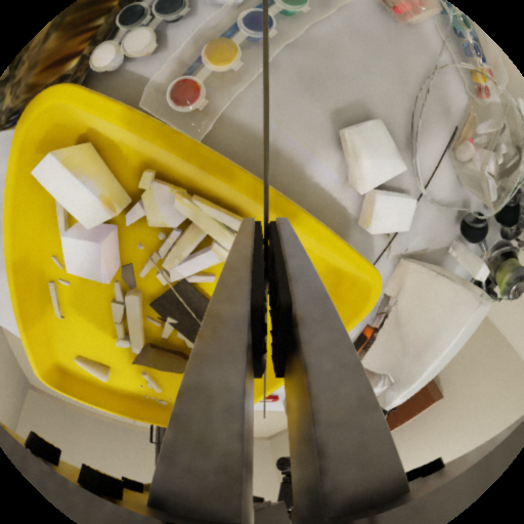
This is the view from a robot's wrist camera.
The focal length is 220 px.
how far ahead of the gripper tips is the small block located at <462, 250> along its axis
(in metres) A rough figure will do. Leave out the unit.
0.09

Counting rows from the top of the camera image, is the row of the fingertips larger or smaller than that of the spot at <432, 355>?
smaller

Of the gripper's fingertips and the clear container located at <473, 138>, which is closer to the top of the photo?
the clear container located at <473, 138>

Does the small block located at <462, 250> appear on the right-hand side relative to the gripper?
yep

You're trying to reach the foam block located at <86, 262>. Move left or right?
left

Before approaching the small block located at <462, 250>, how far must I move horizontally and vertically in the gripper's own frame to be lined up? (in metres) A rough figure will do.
right by 0.24 and down by 0.04

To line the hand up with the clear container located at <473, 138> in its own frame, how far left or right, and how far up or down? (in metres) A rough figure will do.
right by 0.18 and up by 0.08

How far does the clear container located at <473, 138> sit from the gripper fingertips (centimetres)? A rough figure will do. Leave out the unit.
21

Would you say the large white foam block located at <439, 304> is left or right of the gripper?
right

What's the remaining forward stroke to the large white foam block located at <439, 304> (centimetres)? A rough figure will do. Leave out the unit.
6

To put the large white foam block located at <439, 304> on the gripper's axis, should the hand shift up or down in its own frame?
down

